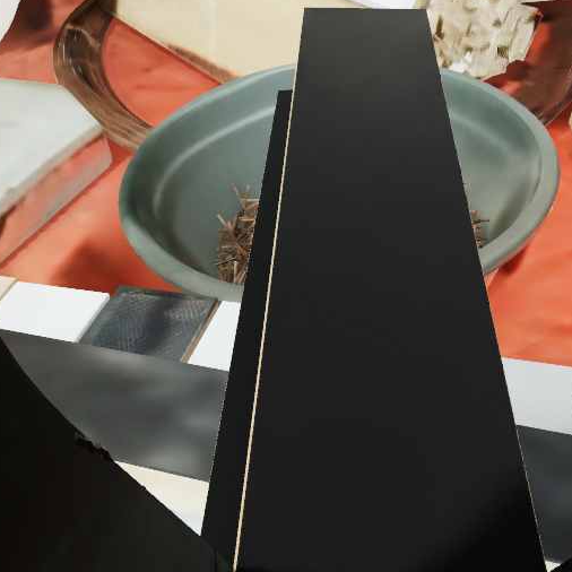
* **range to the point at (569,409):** 23.0 centimetres
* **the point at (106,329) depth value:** 29.0 centimetres
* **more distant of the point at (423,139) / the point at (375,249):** The point at (423,139)
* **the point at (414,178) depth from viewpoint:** 16.0 centimetres
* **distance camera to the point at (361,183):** 15.9 centimetres
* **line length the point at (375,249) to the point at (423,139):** 4.5 centimetres
